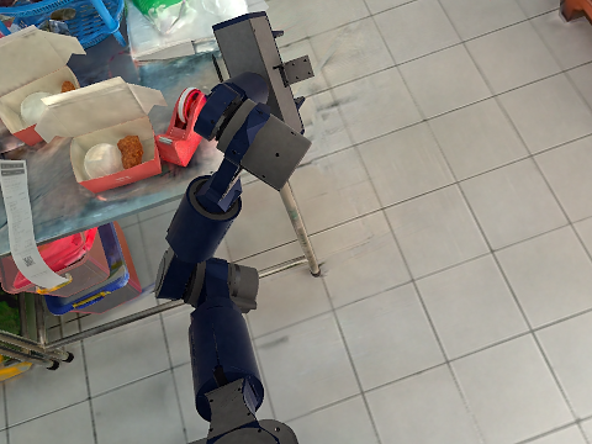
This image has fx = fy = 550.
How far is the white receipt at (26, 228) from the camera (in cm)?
125.5
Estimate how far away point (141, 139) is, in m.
1.283
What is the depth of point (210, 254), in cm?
62.5
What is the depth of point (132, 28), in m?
1.397
